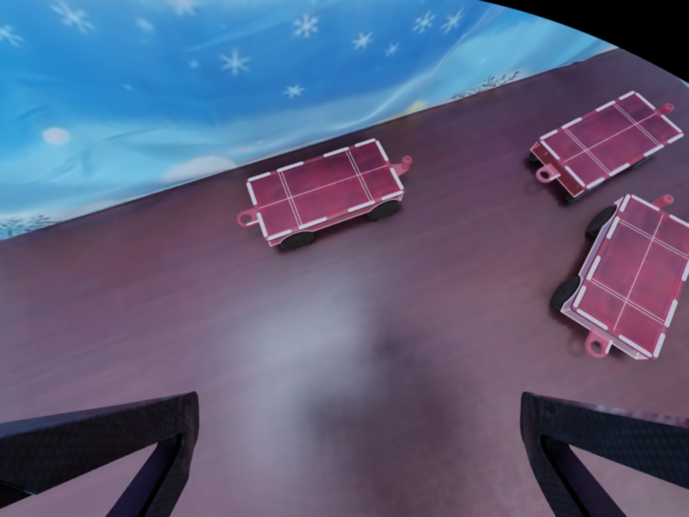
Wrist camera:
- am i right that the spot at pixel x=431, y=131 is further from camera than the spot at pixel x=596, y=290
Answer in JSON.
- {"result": true}
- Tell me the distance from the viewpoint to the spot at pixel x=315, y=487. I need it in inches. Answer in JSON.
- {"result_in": 10.3}
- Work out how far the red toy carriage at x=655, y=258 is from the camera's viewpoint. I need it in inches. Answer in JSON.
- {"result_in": 11.2}
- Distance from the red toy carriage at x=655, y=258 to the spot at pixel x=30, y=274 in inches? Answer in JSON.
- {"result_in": 25.0}
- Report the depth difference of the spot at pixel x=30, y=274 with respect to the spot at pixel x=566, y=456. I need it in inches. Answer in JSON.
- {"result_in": 9.7}
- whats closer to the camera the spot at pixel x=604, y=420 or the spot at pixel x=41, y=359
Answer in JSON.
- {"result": "spot at pixel x=604, y=420"}
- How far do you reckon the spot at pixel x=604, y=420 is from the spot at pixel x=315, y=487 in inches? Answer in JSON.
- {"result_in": 10.7}
